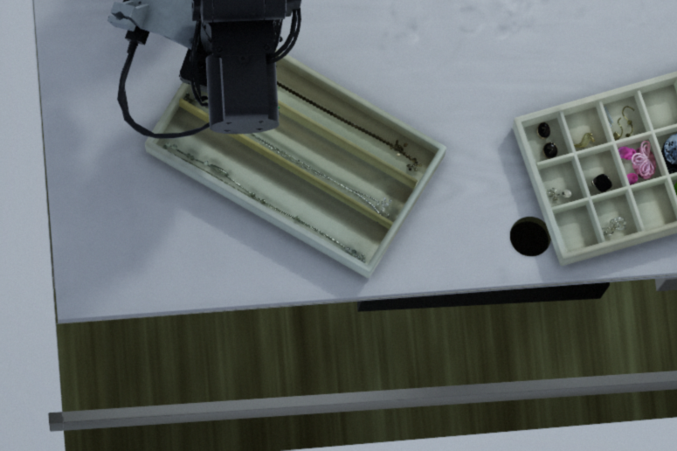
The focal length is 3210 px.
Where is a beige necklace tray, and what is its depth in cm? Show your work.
Pixel: (366, 164)
Edge pixels: (256, 214), (334, 81)
Apparent span = sqrt((334 - 256)^2 + (214 - 81)^2) = 154 px
True span: about 13.7 cm
Depth = focal length * true span / apparent span = 3210 * 13.7 / 154 = 285.6 cm
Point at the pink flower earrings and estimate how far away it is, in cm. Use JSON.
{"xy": [639, 166], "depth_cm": 283.5}
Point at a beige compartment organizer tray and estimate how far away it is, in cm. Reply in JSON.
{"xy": [659, 109], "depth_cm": 286.5}
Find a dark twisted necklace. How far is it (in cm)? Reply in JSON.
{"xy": [395, 147], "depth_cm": 282.7}
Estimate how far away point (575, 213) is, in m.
2.83
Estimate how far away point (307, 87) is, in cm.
283.7
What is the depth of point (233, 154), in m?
2.81
